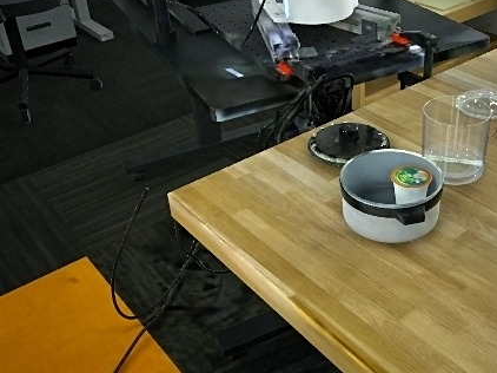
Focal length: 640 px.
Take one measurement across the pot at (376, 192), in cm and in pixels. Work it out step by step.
True size ≈ 12.0 cm
Edges: (340, 186), (439, 205)
Apparent size = sqrt((439 - 340)^2 + (205 - 186)^2) = 101 px
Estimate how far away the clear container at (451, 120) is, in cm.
89.6
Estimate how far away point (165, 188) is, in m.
2.22
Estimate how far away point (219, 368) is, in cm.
154.2
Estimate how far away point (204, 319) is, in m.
1.68
